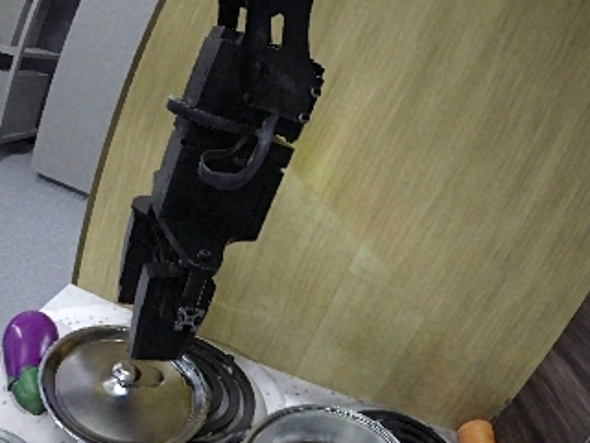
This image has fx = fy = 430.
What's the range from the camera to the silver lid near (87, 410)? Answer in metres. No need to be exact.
0.18m, roughly.

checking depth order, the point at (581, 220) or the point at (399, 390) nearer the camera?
That would be the point at (581, 220).

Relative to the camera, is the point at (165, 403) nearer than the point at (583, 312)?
yes

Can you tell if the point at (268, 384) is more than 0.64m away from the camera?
no

